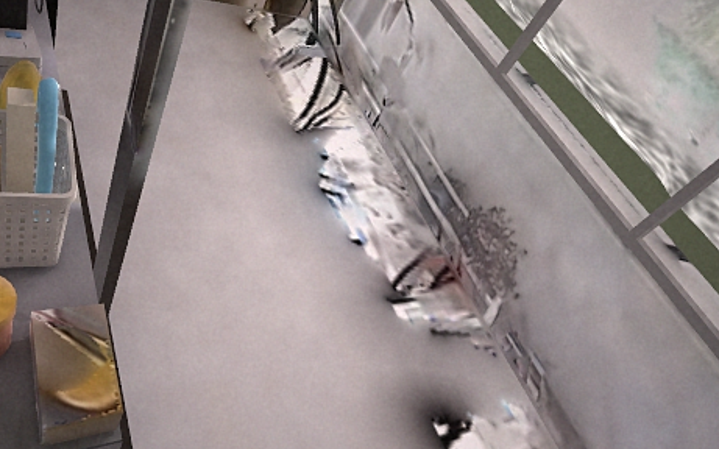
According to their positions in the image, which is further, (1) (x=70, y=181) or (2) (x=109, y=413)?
(1) (x=70, y=181)

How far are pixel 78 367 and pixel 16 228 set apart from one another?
14.3cm

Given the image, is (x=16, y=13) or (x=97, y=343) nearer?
(x=97, y=343)

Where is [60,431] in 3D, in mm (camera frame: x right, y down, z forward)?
(-255, 172, 445)

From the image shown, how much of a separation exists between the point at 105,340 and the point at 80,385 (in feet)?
0.15

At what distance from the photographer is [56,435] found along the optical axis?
17.70 inches

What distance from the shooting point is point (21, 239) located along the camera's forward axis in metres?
0.51

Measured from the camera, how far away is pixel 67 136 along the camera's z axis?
525mm

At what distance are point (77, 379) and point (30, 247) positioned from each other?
0.487 ft

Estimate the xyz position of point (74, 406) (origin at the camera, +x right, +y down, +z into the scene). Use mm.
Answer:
(-246, 153, 450)

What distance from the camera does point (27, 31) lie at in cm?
72.4

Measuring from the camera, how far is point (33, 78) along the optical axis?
0.63m

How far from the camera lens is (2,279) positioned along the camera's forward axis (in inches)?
18.11

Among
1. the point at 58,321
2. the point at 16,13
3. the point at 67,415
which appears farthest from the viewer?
the point at 16,13

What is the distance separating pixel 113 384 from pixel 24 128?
24.3cm

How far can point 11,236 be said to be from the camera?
19.67 inches

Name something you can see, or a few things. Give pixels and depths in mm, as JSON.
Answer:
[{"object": "small beige carton", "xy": [17, 103], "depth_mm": 469}, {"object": "small rectangular box", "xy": [72, 413], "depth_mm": 446}]

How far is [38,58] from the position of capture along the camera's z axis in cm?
70.3
